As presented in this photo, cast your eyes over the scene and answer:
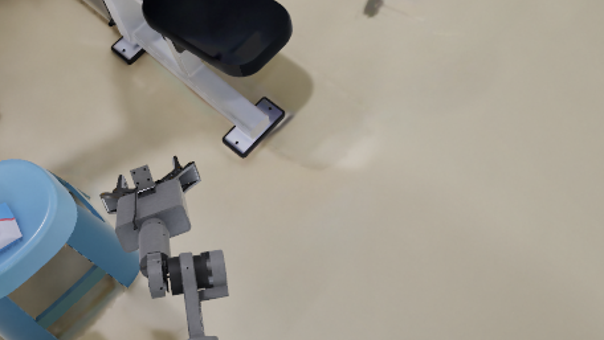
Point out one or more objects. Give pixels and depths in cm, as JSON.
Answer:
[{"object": "blue plastic stool", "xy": [45, 230], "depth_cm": 165.7}]

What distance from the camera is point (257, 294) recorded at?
2026 millimetres

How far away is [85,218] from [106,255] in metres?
0.150

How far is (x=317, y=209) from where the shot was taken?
2.116 metres

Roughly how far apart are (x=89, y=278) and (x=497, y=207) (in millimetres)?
1157

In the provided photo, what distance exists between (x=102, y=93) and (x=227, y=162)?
1.591 feet

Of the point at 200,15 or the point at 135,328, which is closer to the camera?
the point at 200,15

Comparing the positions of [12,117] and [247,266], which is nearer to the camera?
[247,266]

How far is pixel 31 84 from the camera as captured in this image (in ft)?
7.634

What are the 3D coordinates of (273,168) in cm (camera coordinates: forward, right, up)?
(217.3, -8.7, 0.5)

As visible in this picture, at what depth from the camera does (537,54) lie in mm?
2289

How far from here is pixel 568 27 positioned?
2.325 meters

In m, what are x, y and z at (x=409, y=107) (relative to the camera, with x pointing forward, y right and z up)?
(2.234, 0.338, 0.195)

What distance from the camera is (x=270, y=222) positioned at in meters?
2.106

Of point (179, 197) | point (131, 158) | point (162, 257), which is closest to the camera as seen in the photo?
point (162, 257)

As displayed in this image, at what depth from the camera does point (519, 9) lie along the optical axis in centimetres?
235.9

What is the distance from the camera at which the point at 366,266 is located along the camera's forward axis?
204.4 centimetres

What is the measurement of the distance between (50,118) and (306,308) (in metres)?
1.017
